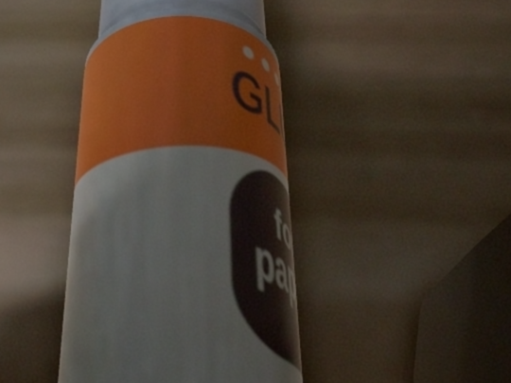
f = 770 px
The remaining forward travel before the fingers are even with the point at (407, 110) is 1.5 inches.
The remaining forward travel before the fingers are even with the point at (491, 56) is 1.8 inches.
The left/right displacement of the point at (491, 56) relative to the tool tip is 2.1 inches to the right.
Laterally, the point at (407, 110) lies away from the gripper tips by 1.5 inches to the right.
